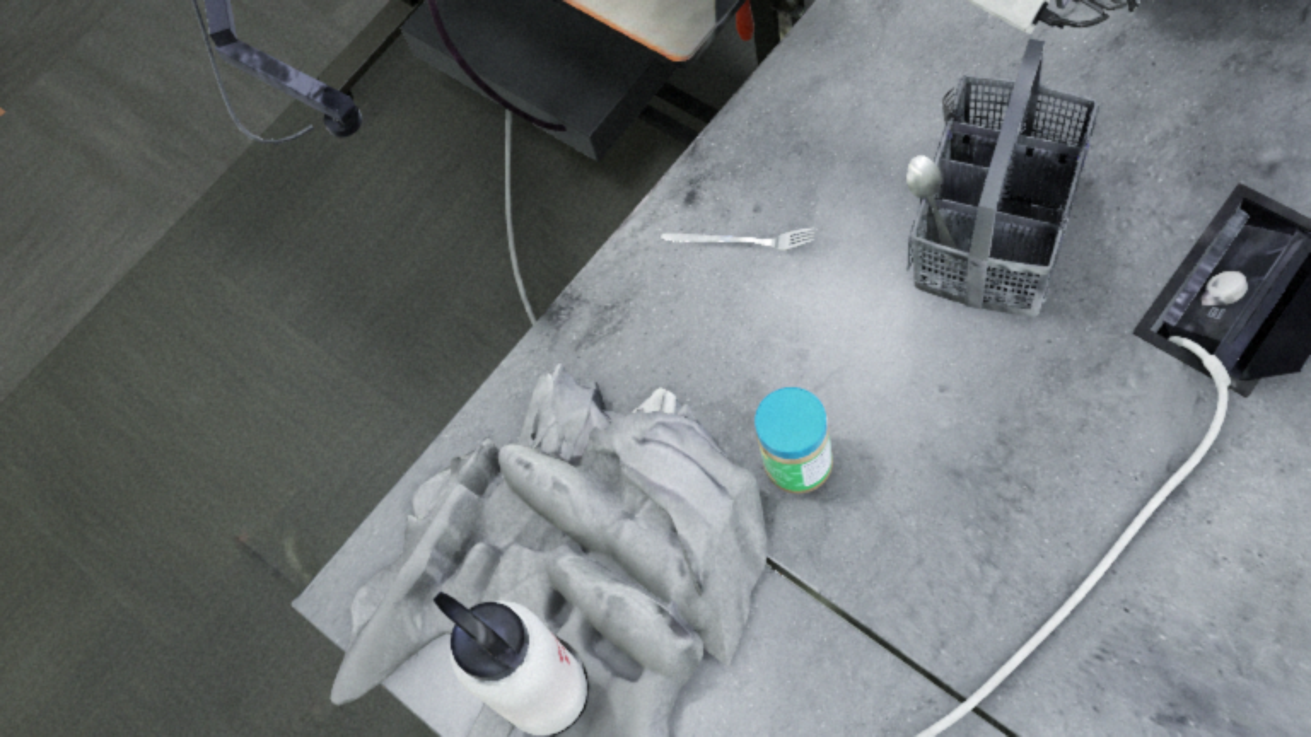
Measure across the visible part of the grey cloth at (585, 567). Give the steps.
Physical size ≈ 38.3 cm
Edges: (406, 523), (749, 608)
Apparent size = sqrt((749 - 406)^2 + (608 - 523)^2) = 353 px
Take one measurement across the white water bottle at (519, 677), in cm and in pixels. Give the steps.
Physical size ≈ 8.6 cm
Edges: (492, 707), (556, 639)
Apparent size = sqrt((556 - 492)^2 + (707 - 639)^2) = 93 px
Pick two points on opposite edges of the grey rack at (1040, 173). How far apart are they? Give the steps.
Physical size ≈ 29.3 cm
Edges: (966, 305), (1044, 41)
Apparent size = sqrt((1044 - 966)^2 + (305 - 41)^2) = 275 px
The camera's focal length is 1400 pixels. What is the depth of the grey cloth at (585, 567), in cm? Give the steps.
Depth = focal length * physical size / apparent size = 1400 * 38.3 / 353 = 151.9 cm
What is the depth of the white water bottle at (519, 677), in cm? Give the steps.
Depth = focal length * physical size / apparent size = 1400 * 8.6 / 93 = 129.5 cm
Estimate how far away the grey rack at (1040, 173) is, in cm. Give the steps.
Depth = focal length * physical size / apparent size = 1400 * 29.3 / 275 = 149.2 cm
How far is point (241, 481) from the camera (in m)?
2.70
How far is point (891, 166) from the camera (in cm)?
166.3
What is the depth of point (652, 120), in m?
2.66
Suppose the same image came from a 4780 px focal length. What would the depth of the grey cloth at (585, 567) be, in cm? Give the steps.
Depth = focal length * physical size / apparent size = 4780 * 38.3 / 353 = 518.6 cm
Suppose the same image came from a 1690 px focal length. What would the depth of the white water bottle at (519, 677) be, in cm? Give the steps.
Depth = focal length * physical size / apparent size = 1690 * 8.6 / 93 = 156.3 cm
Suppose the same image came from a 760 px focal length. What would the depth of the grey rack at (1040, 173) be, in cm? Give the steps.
Depth = focal length * physical size / apparent size = 760 * 29.3 / 275 = 81.0 cm
